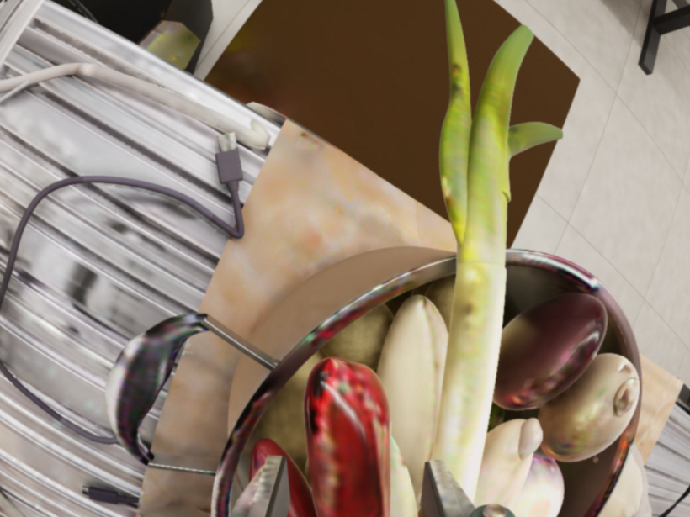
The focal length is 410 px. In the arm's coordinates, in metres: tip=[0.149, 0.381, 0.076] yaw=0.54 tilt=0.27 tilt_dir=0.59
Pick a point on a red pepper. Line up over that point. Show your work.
Red pepper: pixel (358, 469)
Going straight down, the gripper lands at: (352, 468)
Gap right in the image ≈ 0.003 m
Gap up in the image ≈ -0.002 m
Image right, in the arm's axes = (cos(yaw), sin(yaw)) = (cos(0.54), sin(0.54)) = (0.858, 0.514)
Image up, in the arm's axes = (-sin(yaw), cos(yaw)) = (-0.514, 0.858)
Move = gap right × image right + gap up × image up = 0.003 × (0.858, 0.514) + (-0.002) × (-0.514, 0.858) = (0.004, 0.000) m
New position = tip + move = (0.149, 0.381) + (0.004, 0.000) = (0.153, 0.381) m
Distance to move = √(0.004² + 0.000²) = 0.004 m
Already lined up (within 0.02 m)? 0.004 < 0.02, so yes
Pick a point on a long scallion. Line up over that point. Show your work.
Long scallion: pixel (469, 411)
Going straight down, the gripper lands at: (352, 468)
Gap right in the image ≈ 0.044 m
Gap up in the image ≈ 0.017 m
Image right, in the arm's axes = (cos(yaw), sin(yaw)) = (cos(0.54), sin(0.54)) = (0.858, 0.514)
Image up, in the arm's axes = (-sin(yaw), cos(yaw)) = (-0.514, 0.858)
Move = gap right × image right + gap up × image up = 0.044 × (0.858, 0.514) + 0.017 × (-0.514, 0.858) = (0.029, 0.037) m
New position = tip + move = (0.149, 0.381) + (0.029, 0.037) = (0.178, 0.418) m
Distance to move = √(0.029² + 0.037²) = 0.047 m
Already lined up (within 0.02 m)? 0.047 ≥ 0.02, so no
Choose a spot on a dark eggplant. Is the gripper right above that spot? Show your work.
Dark eggplant: pixel (562, 334)
Going straight down, the gripper lands at: (352, 468)
Gap right in the image ≈ 0.098 m
Gap up in the image ≈ 0.037 m
Image right, in the arm's axes = (cos(yaw), sin(yaw)) = (cos(0.54), sin(0.54)) = (0.858, 0.514)
Image up, in the arm's axes = (-sin(yaw), cos(yaw)) = (-0.514, 0.858)
Move = gap right × image right + gap up × image up = 0.098 × (0.858, 0.514) + 0.037 × (-0.514, 0.858) = (0.065, 0.082) m
New position = tip + move = (0.149, 0.381) + (0.065, 0.082) = (0.214, 0.463) m
Distance to move = √(0.065² + 0.082²) = 0.105 m
Lined up (within 0.02 m)? 0.105 ≥ 0.02, so no
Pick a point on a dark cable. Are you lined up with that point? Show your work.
Dark cable: pixel (226, 156)
Going straight down, the gripper lands at: (352, 468)
Gap right in the image ≈ -0.043 m
Gap up in the image ≈ 0.126 m
Image right, in the arm's axes = (cos(yaw), sin(yaw)) = (cos(0.54), sin(0.54)) = (0.858, 0.514)
Image up, in the arm's axes = (-sin(yaw), cos(yaw)) = (-0.514, 0.858)
Move = gap right × image right + gap up × image up = -0.043 × (0.858, 0.514) + 0.126 × (-0.514, 0.858) = (-0.102, 0.086) m
New position = tip + move = (0.149, 0.381) + (-0.102, 0.086) = (0.047, 0.467) m
Distance to move = √((-0.102)² + 0.086²) = 0.133 m
Lined up (within 0.02 m)? 0.133 ≥ 0.02, so no
